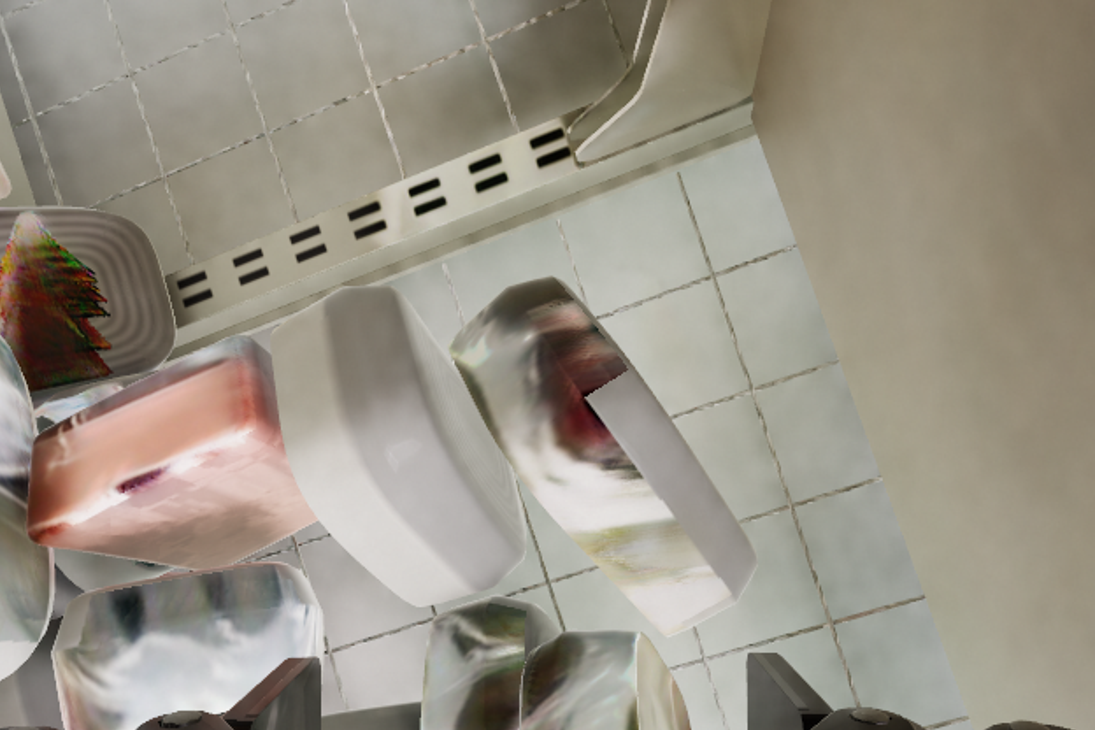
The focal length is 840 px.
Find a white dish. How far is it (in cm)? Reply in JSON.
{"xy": [371, 432], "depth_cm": 24.9}
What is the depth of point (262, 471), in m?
0.292
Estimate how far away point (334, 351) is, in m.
0.267
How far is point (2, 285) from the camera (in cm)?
35.2
